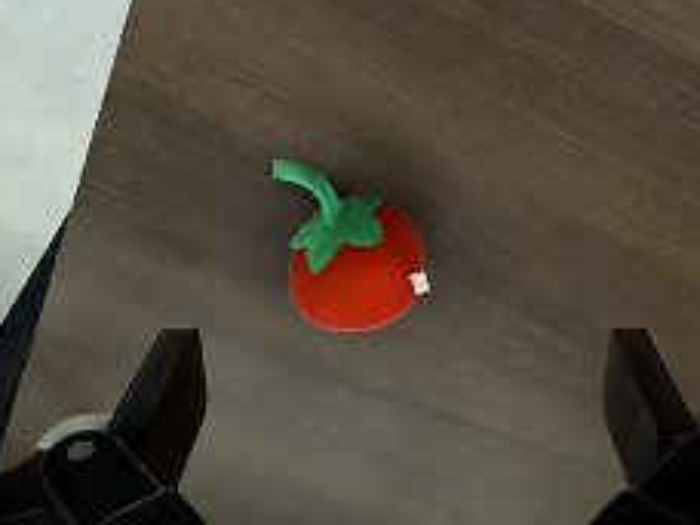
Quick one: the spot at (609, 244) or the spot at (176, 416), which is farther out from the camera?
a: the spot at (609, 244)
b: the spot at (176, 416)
a
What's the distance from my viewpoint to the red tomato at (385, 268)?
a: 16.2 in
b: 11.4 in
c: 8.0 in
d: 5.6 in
b
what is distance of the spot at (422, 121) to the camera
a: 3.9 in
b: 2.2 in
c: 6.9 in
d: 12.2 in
d
